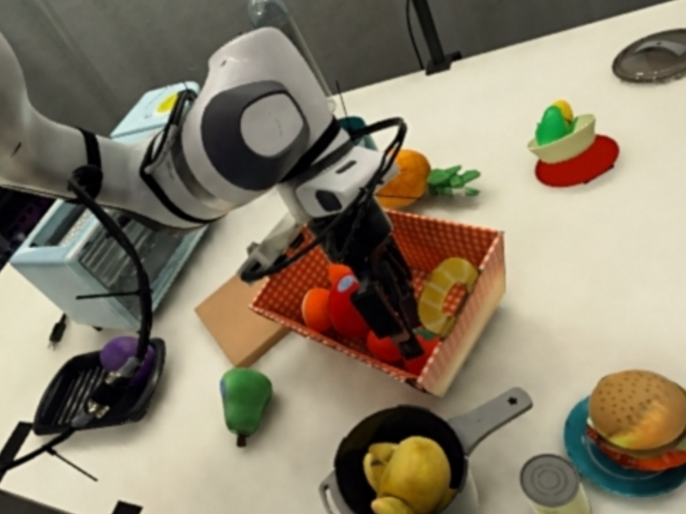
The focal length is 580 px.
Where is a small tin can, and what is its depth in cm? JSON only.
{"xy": [558, 503], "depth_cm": 43.7}
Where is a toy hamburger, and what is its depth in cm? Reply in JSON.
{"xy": [655, 423], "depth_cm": 43.7}
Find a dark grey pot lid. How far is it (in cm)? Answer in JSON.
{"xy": [669, 57], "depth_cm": 75.8}
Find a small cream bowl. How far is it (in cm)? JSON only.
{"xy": [578, 138], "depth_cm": 69.1}
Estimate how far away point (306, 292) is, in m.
0.763
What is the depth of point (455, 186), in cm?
76.2
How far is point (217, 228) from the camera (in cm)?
109.0
